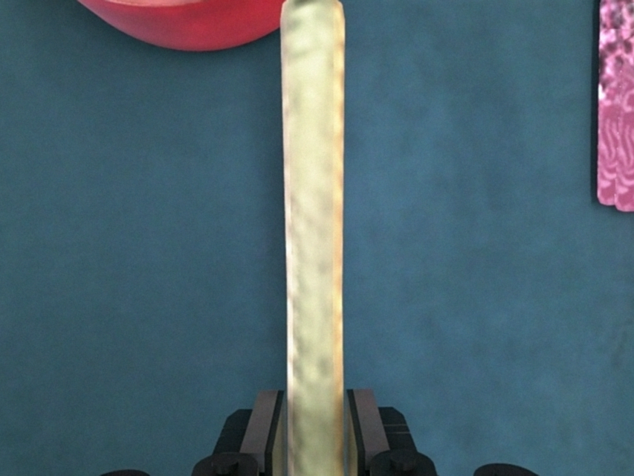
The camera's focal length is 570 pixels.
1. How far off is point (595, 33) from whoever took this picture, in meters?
That's 0.185 m.
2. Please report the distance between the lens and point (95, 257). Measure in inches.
The depth is 7.6 in.
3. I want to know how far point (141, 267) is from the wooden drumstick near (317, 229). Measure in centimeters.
Around 8.6 cm.
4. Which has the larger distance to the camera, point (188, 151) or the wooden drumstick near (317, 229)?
It's point (188, 151).
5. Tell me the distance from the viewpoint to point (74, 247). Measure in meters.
The camera is 0.193 m from point (74, 247).
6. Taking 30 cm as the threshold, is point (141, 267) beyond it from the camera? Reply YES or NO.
NO
